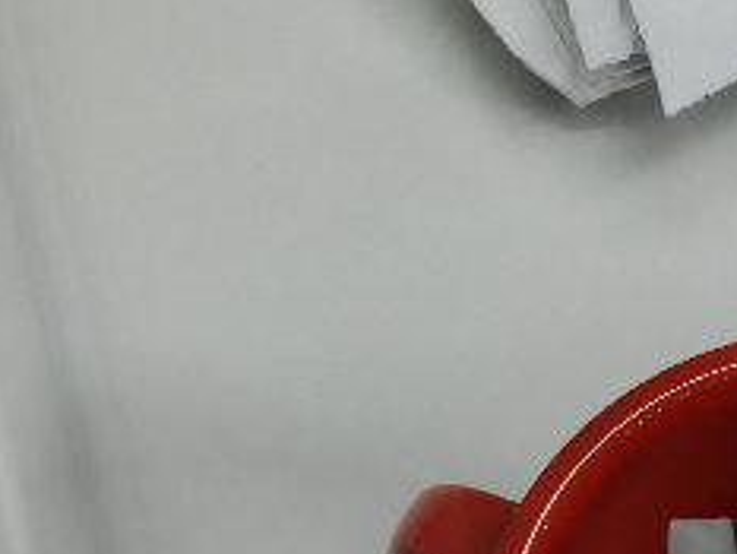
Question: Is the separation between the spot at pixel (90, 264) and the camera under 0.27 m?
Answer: No

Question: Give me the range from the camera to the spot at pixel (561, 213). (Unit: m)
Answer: 0.343 m

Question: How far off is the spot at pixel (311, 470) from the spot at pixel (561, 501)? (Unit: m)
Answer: 0.102 m

